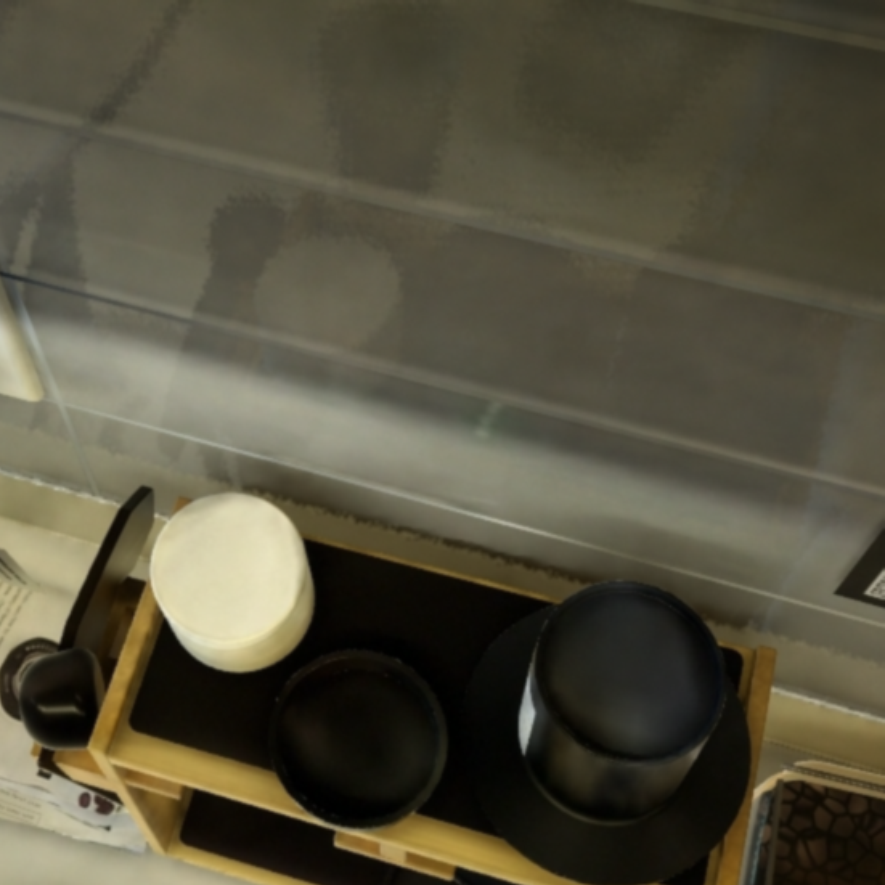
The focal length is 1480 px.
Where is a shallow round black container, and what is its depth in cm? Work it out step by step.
Location: (365, 760)
Edge pixels: (294, 675), (422, 803)
Apparent span = sqrt((422 - 294)**2 + (803 - 675)**2) = 181 px
Actual span ~ 7.1 cm
Depth = focal length * actual span / apparent span = 1480 * 7.1 / 181 = 58.1 cm
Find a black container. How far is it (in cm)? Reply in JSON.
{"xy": [583, 701], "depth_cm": 51.1}
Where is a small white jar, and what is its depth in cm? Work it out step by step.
Location: (216, 567)
Edge pixels: (195, 501), (276, 663)
Apparent span = sqrt((276 - 195)**2 + (663 - 501)**2) = 181 px
Actual span ~ 7.4 cm
Depth = focal length * actual span / apparent span = 1480 * 7.4 / 181 = 60.5 cm
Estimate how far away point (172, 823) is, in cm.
75.8
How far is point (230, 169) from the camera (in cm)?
46.0
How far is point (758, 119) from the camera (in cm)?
36.7
